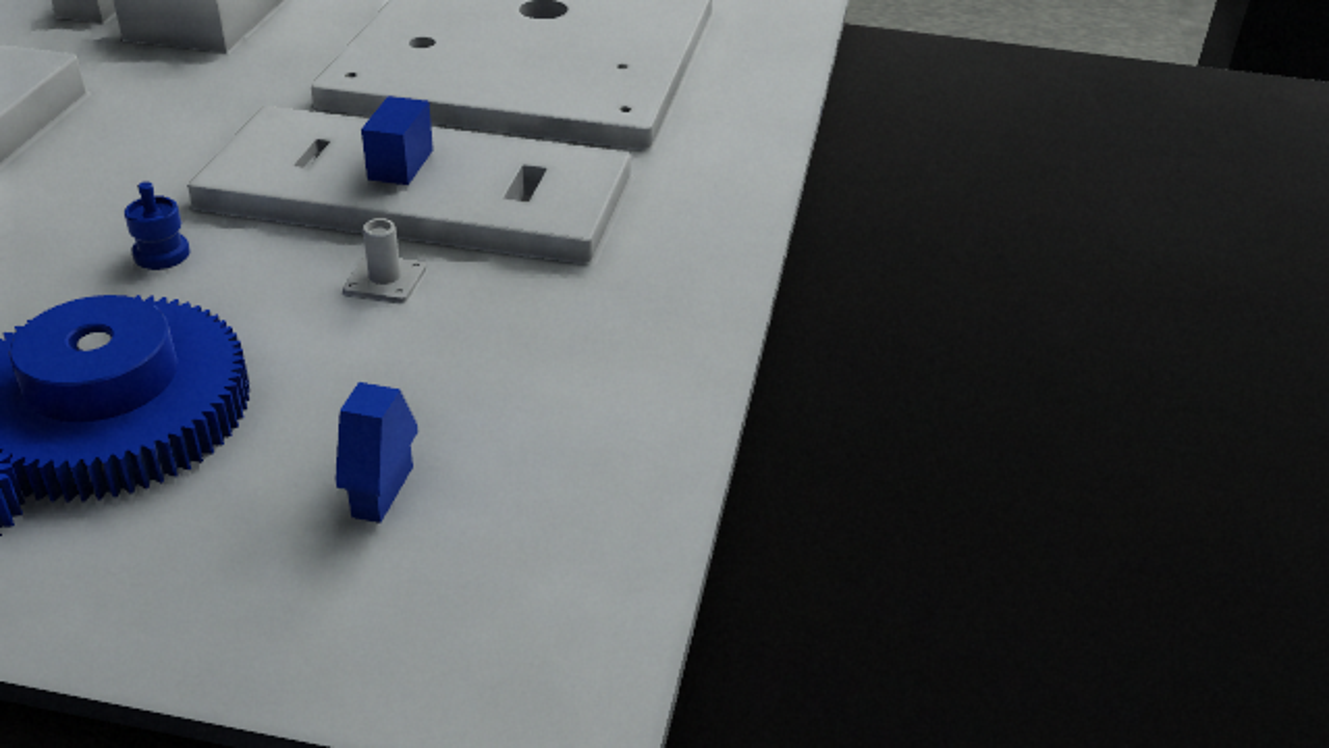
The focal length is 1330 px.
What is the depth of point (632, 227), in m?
0.375
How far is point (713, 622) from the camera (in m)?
0.271
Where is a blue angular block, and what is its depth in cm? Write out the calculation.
Location: (366, 453)
Endpoints: (365, 521), (382, 386)
Span in the image = √((382 - 365)² + (521 - 386)²) = 136 px
Actual span ≈ 2.9 cm
Distance = focal length · actual span / span in the image = 1330 · 2.9 / 136 = 28.4 cm
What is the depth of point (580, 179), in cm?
37.9
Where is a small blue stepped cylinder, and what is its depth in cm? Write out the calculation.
Location: (152, 246)
Endpoints: (143, 180), (165, 269)
Span in the image = √((165 - 143)² + (269 - 180)²) = 92 px
Actual span ≈ 2.4 cm
Distance = focal length · actual span / span in the image = 1330 · 2.4 / 92 = 34.7 cm
